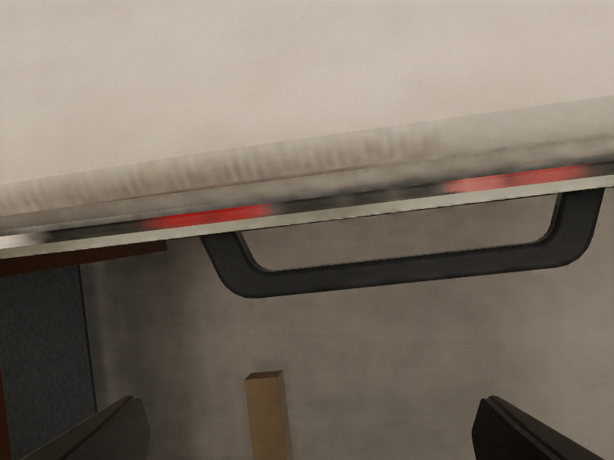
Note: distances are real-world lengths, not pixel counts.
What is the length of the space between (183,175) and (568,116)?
0.044 meters

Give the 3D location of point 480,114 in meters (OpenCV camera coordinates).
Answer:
(0.019, -0.013, 0.076)

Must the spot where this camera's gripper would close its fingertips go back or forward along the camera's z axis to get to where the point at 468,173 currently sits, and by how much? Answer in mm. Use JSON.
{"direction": "back", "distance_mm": 78}

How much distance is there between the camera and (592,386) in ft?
1.908

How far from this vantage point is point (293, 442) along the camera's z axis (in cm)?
62.3

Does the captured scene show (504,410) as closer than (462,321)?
Yes

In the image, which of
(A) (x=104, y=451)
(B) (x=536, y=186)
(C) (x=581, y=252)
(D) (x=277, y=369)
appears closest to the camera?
(A) (x=104, y=451)

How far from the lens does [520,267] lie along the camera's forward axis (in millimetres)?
203

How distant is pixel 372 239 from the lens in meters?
0.607

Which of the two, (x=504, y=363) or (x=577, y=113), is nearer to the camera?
(x=577, y=113)

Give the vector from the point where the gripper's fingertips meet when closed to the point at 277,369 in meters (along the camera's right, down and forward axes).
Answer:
(-0.027, 0.095, 0.505)

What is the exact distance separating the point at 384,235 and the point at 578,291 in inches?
6.70

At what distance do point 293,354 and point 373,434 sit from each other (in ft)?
0.330

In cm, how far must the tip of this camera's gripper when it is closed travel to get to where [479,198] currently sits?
7.5

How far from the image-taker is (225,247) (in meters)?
0.216

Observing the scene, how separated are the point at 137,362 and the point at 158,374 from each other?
24 mm

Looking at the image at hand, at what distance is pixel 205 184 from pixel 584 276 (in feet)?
1.827

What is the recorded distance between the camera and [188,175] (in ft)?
0.268

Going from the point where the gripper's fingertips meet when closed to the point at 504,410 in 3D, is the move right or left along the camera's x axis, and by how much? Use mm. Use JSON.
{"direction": "right", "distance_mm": 30}

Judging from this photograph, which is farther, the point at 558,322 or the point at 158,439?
the point at 158,439

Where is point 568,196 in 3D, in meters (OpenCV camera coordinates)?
(0.076, -0.010, 0.200)

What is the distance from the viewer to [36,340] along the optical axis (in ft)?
1.771

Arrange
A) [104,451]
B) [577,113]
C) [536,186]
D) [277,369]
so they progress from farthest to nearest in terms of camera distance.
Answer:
[277,369]
[536,186]
[104,451]
[577,113]

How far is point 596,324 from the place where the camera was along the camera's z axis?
58.0 cm

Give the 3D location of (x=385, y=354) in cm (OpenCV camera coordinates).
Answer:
(7.0, 11.0, 60.8)

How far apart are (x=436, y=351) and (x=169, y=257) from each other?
10.10 inches

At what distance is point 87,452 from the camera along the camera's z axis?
8.8 centimetres
